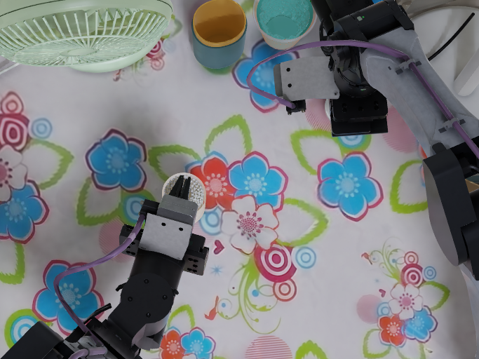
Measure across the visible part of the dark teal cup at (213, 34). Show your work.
Real span ≈ 6.7 cm
Edge pixels: (192, 34), (246, 34)
Apparent span = 246 - 192 = 54 px
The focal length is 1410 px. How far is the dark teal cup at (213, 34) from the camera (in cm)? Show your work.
Distance = focal length × real span / apparent span = 1410 × 6.7 / 54 = 174.9 cm
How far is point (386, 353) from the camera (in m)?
1.74
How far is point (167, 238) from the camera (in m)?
1.57
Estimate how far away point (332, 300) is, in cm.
175.8
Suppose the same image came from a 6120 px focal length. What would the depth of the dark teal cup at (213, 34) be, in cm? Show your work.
Distance = focal length × real span / apparent span = 6120 × 6.7 / 54 = 759.3 cm
